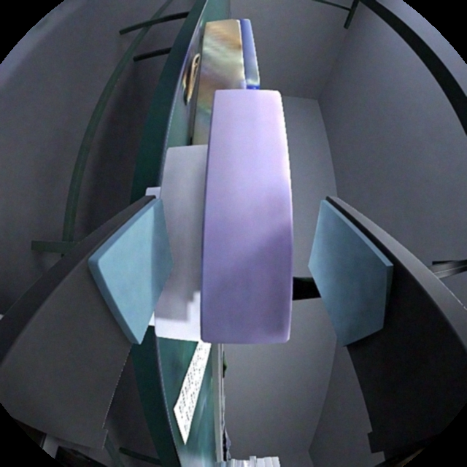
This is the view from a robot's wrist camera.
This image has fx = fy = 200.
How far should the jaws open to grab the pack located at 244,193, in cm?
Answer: 3.0 centimetres.
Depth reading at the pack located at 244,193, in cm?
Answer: 6.6 centimetres.
